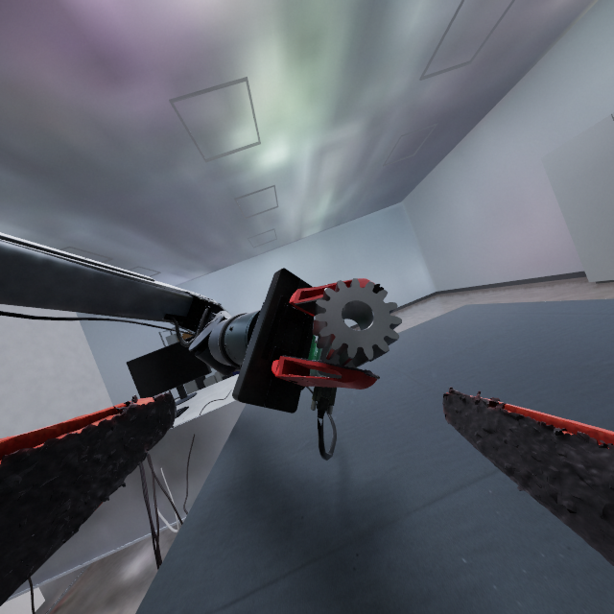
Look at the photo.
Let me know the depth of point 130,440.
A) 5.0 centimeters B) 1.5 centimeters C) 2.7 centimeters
A

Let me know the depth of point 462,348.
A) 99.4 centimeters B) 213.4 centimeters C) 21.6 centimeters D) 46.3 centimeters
D

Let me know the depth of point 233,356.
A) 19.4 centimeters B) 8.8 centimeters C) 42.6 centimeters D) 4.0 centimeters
A

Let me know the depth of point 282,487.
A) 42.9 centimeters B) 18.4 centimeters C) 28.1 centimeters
C

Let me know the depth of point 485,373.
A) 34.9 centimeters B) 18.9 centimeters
A

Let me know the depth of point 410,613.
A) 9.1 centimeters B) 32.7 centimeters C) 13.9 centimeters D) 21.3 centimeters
C

